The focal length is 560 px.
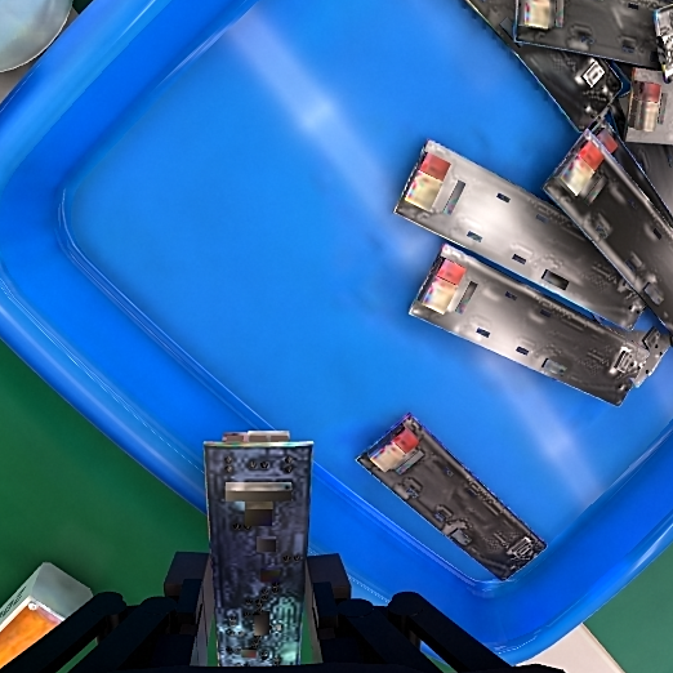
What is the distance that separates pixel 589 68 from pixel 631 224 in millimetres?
48

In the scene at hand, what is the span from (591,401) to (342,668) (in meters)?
0.14

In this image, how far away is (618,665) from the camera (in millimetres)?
284

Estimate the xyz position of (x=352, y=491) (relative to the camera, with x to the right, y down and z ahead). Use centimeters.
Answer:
(0.6, 5.2, 18.4)

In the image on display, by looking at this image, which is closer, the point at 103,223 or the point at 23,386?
the point at 103,223

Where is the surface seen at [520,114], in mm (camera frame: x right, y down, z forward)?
(56, -62, 150)

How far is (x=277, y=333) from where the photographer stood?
0.16m

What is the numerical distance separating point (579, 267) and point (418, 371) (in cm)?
5.9

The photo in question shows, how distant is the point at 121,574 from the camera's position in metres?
0.21

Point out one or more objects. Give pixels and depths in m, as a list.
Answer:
- circuit board [275,534]: 0.126 m

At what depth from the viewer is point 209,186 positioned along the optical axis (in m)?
0.14

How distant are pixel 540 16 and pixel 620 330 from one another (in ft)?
0.35

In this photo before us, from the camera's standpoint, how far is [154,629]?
0.302 feet

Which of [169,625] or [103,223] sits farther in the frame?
[103,223]

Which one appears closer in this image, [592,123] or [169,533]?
[592,123]

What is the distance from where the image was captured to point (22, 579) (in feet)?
0.69

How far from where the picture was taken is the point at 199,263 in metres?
0.15

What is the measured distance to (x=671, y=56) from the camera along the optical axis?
0.431 ft
